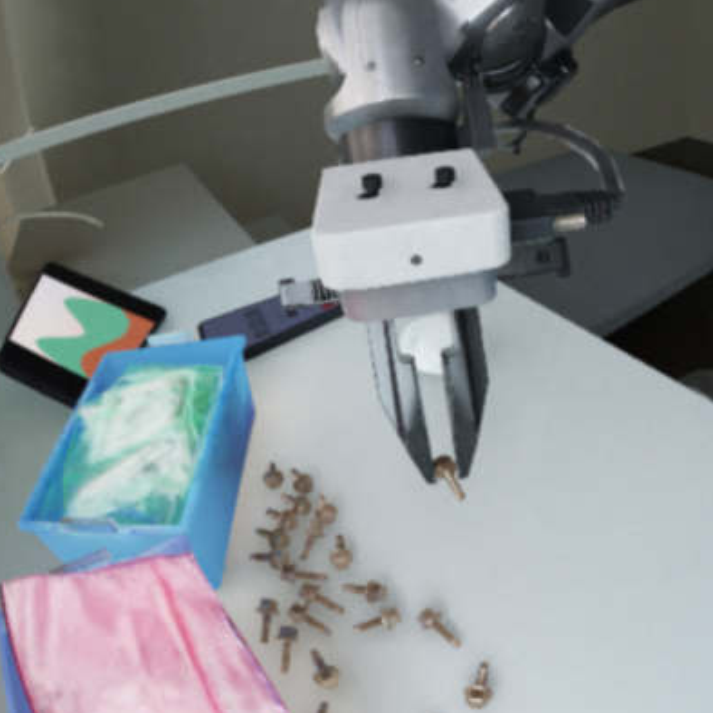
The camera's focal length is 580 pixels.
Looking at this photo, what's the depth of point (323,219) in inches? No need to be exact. ~6 in
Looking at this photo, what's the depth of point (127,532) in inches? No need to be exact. ~9 in
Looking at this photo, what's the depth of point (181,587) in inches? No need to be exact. ~8 in
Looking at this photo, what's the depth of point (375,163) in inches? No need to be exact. ~7 in
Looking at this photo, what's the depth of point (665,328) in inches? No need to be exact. ~60 in
